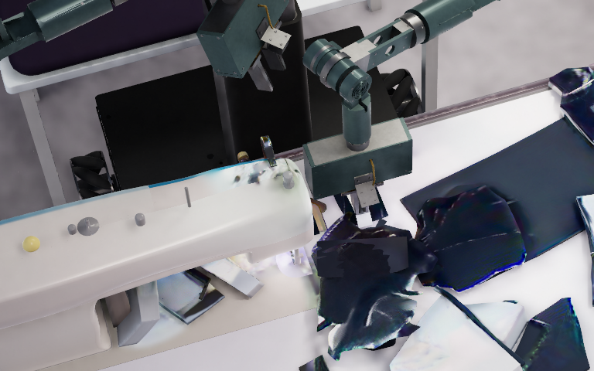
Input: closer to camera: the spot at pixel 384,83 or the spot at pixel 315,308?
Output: the spot at pixel 315,308
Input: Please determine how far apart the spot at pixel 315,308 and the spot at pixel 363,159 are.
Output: 23 centimetres
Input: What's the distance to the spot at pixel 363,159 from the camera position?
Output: 243 centimetres
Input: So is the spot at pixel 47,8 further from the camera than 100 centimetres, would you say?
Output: yes
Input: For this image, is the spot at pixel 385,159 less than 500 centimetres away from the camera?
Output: yes
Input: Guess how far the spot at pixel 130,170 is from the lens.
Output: 325 centimetres
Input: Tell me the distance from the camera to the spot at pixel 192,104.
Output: 333 centimetres
